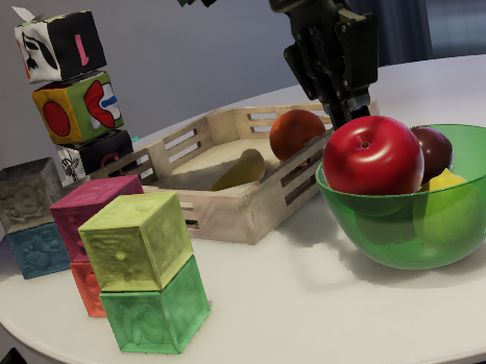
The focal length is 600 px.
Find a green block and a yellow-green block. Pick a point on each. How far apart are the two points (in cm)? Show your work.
Green block: pixel (173, 311), depth ≈ 44.1 cm
Yellow-green block: pixel (114, 241), depth ≈ 42.0 cm
Gap in the image plane ≈ 6.5 cm
Depth gap = 44.1 - 42.0 = 2.1 cm
Total distance = sqrt(gap in the image plane^2 + depth gap^2) = sqrt(6.5^2 + 2.1^2) = 6.8 cm
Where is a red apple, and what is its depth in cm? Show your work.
Position in the image: (384, 145)
Opposite edges: (323, 155), (423, 155)
Size in the image = 423 - 323 = 100 px
Physical size ≈ 7.2 cm
Depth = focal length * physical size / size in the image = 600 * 7.2 / 100 = 43.2 cm
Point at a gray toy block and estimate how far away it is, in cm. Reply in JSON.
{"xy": [15, 187], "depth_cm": 59.6}
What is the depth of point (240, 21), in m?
1.512
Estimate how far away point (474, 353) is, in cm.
37.2
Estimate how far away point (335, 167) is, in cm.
43.4
